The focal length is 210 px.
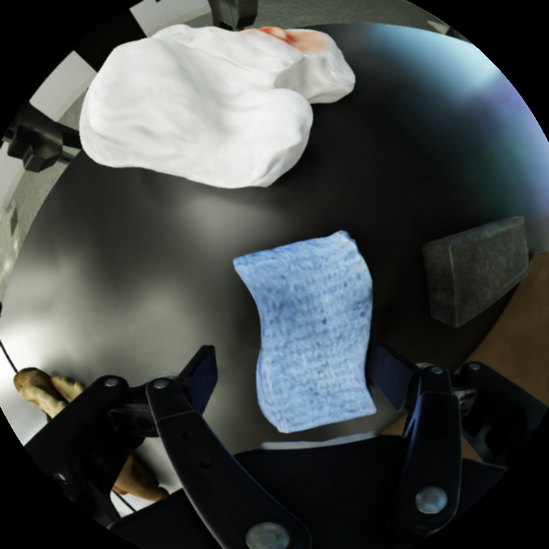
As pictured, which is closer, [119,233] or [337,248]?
[337,248]

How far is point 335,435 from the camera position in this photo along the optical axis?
5.05 inches

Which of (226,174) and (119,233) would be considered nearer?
(226,174)

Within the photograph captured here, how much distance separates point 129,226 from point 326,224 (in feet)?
0.42

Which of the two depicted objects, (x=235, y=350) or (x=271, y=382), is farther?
(x=235, y=350)

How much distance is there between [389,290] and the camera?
11.9cm

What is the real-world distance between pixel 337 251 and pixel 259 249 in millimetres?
45

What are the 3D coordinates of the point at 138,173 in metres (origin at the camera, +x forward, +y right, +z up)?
(0.113, -0.095, 0.071)

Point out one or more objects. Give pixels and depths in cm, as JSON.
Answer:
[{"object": "blue sponge", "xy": [324, 296], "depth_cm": 9.9}, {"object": "crumpled white cloth", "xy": [221, 96], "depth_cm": 7.2}, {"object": "grey block", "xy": [469, 273], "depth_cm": 8.9}]

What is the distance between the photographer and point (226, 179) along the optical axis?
95mm

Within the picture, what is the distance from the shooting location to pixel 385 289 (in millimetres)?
118

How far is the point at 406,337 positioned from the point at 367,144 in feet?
0.44

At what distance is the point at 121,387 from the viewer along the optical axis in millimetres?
49

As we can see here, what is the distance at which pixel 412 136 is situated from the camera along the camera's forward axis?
109 millimetres

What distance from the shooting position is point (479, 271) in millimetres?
89

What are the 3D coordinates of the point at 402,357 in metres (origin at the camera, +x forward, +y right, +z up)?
(0.075, 0.056, -0.037)

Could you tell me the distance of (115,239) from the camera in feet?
0.39

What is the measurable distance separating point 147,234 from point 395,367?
6.15 inches
